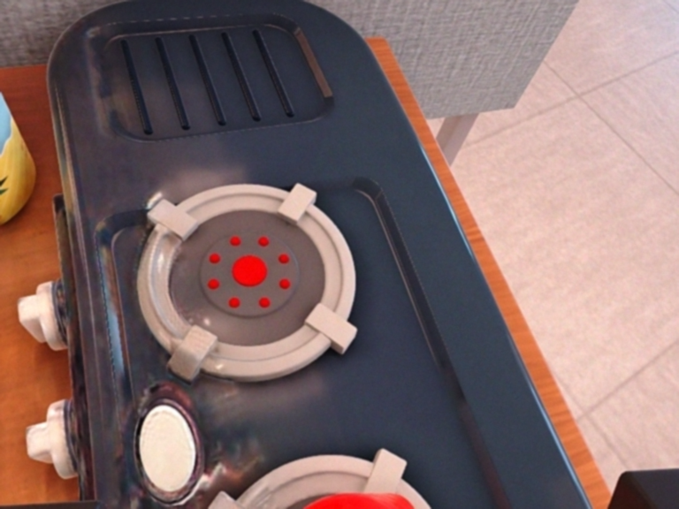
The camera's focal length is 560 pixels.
How far is the surface at (520, 220) from the surface at (213, 171)?
=> 43.4 in
Are the camera and the surface at (406, 25) less than 30 in apart? Yes or no?
=> yes
Tell me the distance between the camera and the surface at (520, 220).
=> 48.7 in
what's the real distance the surface at (406, 25) to the surface at (589, 385)
=> 35.8 in
Could you figure out which of the surface at (557, 449) and the surface at (623, 255) is farther away?
=> the surface at (623, 255)
